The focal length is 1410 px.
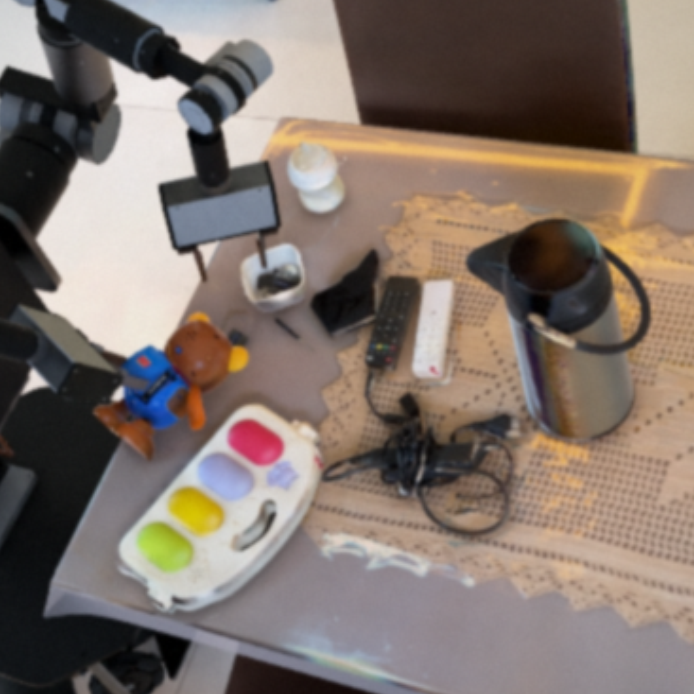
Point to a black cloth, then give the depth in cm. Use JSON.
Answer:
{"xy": [358, 311], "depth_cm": 190.3}

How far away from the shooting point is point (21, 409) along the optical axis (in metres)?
2.59

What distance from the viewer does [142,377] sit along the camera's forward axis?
1.80 meters

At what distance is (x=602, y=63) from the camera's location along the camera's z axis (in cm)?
206.4

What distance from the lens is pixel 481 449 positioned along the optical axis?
5.667ft

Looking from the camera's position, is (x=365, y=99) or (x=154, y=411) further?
(x=365, y=99)

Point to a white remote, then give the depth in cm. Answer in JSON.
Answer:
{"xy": [435, 314], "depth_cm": 186.8}

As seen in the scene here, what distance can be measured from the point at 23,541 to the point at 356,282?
86.3cm

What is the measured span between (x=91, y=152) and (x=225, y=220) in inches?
16.93

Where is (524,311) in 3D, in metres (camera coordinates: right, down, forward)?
(0.194, -0.039, 1.549)

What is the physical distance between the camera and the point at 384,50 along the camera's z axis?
2164mm

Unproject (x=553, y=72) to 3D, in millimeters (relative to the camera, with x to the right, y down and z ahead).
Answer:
(306, -408, 2103)

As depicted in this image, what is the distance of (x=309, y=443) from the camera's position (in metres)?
1.79

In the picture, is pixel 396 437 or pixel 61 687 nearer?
pixel 396 437

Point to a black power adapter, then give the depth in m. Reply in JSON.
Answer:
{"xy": [458, 458], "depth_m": 1.706}

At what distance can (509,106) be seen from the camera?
217.0 centimetres

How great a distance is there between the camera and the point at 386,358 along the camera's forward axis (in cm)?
185.4

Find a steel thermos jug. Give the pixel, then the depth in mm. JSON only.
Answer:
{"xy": [562, 318], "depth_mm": 1537}

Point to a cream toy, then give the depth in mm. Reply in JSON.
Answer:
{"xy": [203, 547], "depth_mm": 1742}

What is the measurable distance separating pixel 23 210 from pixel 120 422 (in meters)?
0.38

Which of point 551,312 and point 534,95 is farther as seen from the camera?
point 534,95

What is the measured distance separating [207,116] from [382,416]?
0.45m
